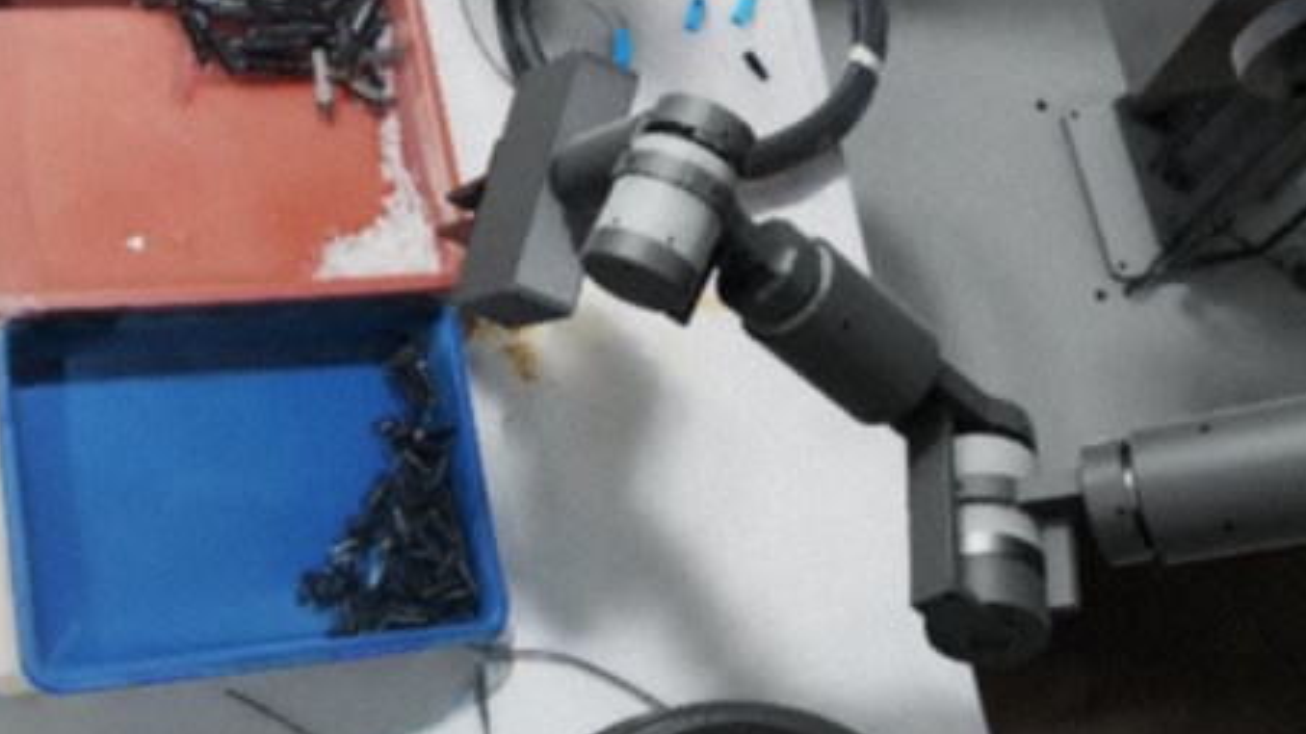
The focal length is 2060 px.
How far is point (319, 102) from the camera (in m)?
1.460
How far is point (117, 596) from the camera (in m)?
1.264
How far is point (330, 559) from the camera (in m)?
1.329
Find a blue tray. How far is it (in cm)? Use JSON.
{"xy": [235, 478], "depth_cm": 132.4}
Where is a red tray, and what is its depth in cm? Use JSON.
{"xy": [105, 111], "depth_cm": 139.8}
